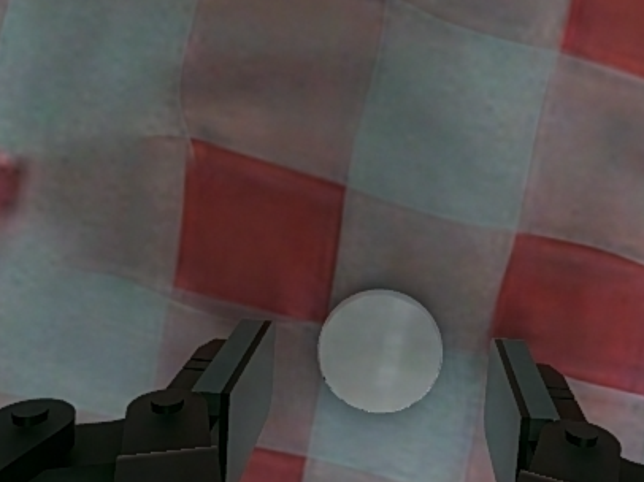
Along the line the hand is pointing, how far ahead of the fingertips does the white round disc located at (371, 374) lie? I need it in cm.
It's 1.2 cm.
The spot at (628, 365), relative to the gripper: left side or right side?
Looks like right.
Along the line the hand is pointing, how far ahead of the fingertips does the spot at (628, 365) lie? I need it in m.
About 0.019 m.
